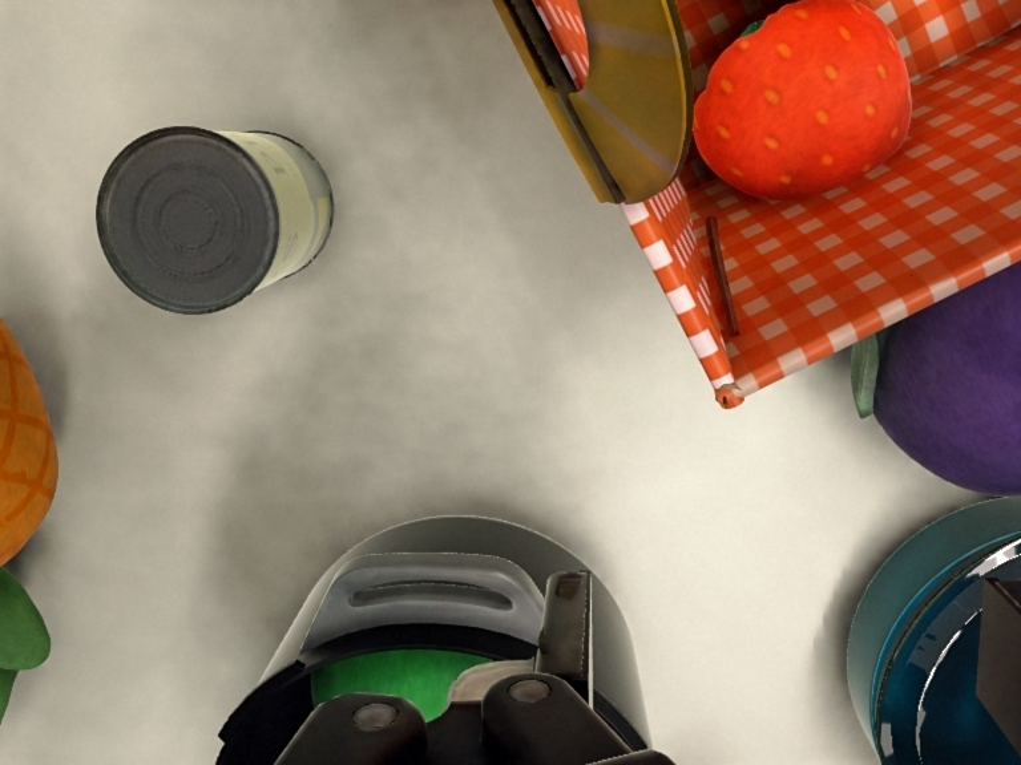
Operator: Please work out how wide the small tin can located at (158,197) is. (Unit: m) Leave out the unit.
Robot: 0.042
